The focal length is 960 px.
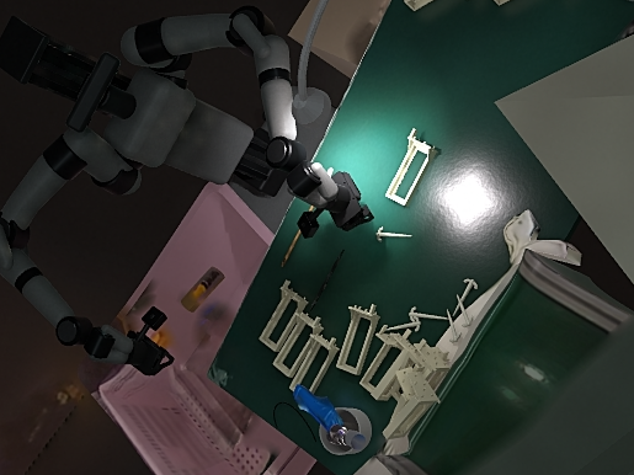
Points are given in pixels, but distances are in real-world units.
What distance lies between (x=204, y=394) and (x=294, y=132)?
1.16 m

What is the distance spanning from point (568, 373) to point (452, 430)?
0.24 meters

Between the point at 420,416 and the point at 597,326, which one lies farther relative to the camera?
the point at 420,416

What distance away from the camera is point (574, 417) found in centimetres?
167.9

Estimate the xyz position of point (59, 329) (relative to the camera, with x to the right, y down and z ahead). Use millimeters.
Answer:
(-553, 197, 2043)

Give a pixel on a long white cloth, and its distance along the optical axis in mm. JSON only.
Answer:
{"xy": [525, 235], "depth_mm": 1889}

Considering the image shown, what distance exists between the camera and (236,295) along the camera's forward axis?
2801 millimetres

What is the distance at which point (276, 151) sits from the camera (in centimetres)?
186.0

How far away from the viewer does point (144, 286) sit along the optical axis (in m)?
2.59

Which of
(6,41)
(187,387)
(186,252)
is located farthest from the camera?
(187,387)

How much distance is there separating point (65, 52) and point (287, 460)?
3.483 feet

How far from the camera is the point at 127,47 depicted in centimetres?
203.7

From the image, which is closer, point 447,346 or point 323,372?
point 447,346

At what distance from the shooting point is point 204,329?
281.7cm

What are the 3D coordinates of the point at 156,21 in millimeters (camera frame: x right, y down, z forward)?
(-336, -454, 2022)

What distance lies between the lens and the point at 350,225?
6.393ft

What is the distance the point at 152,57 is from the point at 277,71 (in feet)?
1.01

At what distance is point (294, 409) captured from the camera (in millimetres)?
2082
